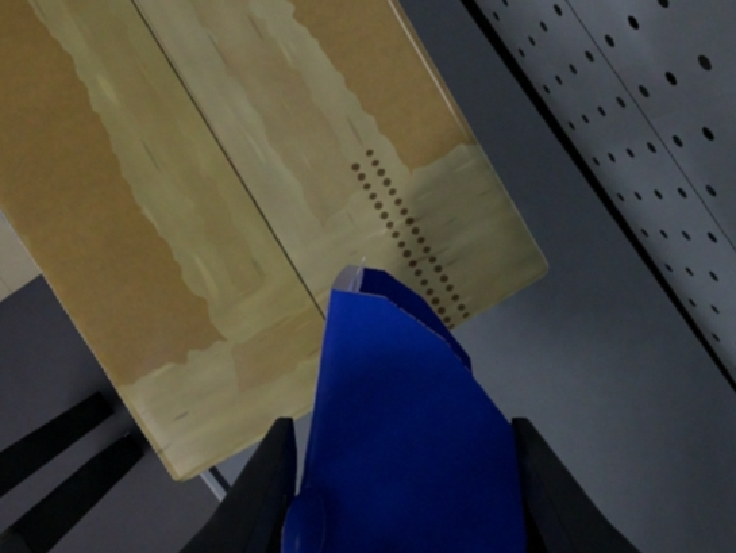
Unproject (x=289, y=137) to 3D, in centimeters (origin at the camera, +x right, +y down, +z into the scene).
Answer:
(-2.6, -4.6, 20.5)

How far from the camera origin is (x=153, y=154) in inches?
8.16

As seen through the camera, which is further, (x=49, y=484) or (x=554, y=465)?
(x=49, y=484)

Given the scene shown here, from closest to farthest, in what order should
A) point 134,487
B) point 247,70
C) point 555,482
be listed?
point 555,482 → point 247,70 → point 134,487

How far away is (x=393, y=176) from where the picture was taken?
0.206 meters

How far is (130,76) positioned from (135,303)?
7.4cm

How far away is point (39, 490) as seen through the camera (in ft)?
3.882

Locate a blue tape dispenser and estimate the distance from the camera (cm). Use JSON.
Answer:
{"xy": [400, 388], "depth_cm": 11.6}

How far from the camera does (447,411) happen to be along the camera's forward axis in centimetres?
11.6

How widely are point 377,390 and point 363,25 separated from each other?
13.3 cm

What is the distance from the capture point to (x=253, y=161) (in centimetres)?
20.6

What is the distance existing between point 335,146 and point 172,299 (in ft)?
0.243

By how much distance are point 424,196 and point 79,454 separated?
1.166 meters

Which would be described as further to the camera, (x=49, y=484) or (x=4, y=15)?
(x=49, y=484)

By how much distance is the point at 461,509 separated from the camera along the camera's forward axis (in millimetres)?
118

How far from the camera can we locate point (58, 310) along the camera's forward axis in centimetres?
114.9

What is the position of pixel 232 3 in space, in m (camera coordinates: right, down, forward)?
(-0.044, -0.088, 0.202)

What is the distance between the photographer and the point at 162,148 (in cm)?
20.7
